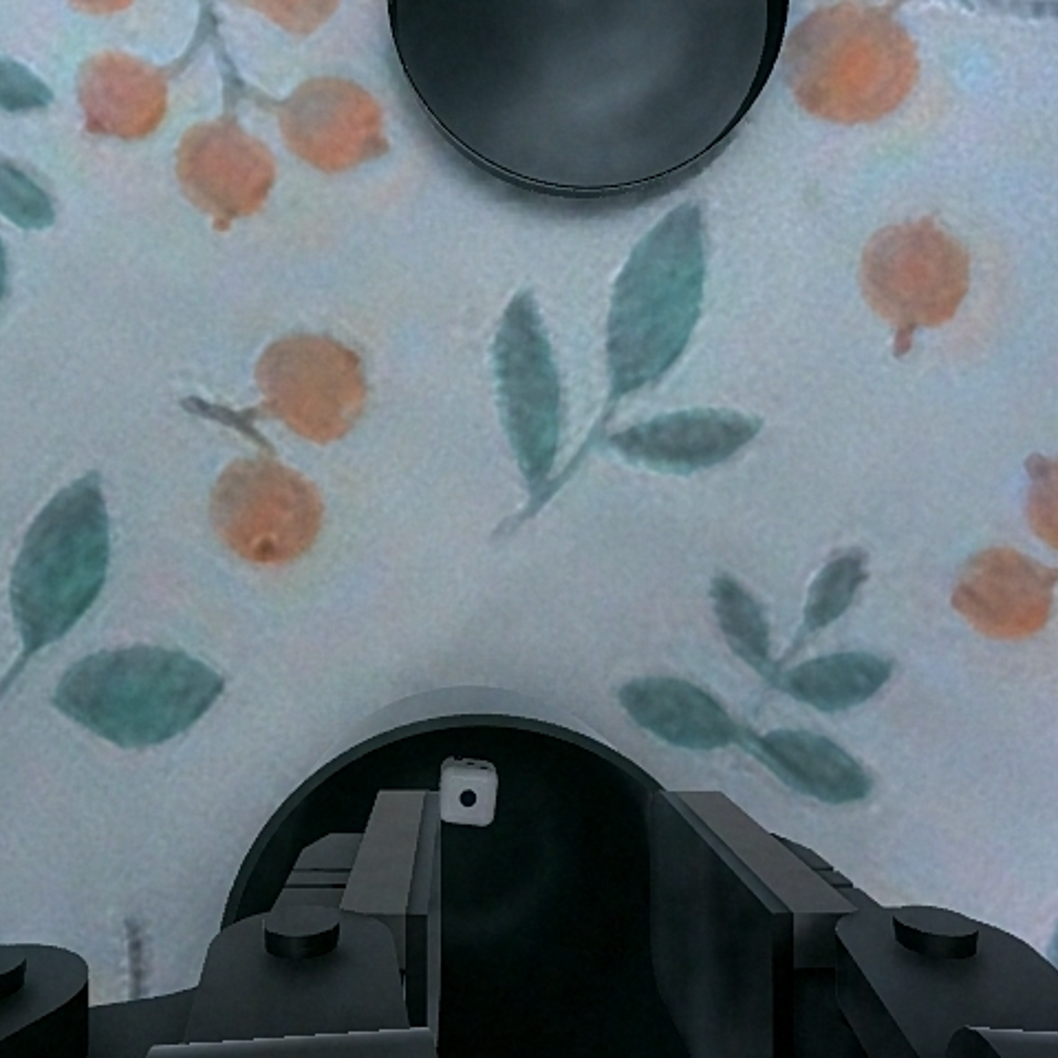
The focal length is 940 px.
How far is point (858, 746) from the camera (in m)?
0.208
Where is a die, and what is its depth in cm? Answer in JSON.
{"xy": [468, 776], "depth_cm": 19.3}
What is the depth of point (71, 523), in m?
0.208
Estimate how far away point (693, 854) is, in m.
0.089
